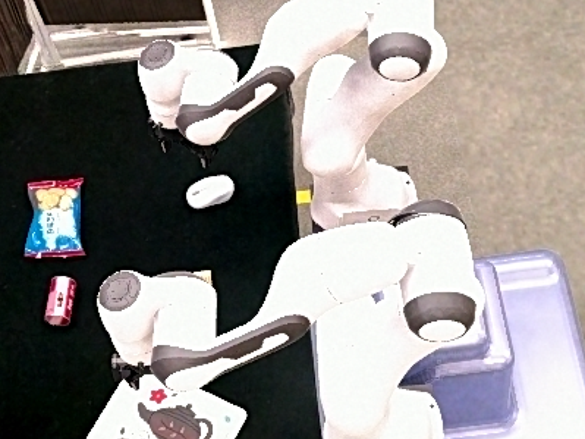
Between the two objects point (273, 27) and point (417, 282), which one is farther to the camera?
point (273, 27)

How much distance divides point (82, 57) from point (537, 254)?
1.617 meters

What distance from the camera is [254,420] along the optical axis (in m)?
2.491

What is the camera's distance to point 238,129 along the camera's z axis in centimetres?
284.2

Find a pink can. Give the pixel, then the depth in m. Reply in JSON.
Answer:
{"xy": [62, 291], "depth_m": 2.616}

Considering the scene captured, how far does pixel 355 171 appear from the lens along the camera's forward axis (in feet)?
8.223

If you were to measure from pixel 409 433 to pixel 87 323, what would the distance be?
0.715m

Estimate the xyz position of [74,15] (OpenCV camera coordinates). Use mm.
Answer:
(-645, -602, 3732)

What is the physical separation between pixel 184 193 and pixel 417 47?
0.858 meters

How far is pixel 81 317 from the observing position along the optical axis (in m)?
2.639

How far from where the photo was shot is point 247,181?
2771 mm

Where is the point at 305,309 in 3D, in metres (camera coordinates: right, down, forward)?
(0.019, 0.129, 1.860)

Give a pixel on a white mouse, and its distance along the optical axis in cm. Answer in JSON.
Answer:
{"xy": [217, 193], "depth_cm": 272.8}

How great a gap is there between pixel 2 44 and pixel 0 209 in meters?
0.888

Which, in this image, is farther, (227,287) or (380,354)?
(227,287)

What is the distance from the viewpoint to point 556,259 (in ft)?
9.841

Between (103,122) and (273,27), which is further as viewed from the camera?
(103,122)

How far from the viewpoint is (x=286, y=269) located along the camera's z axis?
186.7cm

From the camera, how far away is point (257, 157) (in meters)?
2.800

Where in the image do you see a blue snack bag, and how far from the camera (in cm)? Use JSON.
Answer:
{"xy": [49, 215], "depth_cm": 272.2}
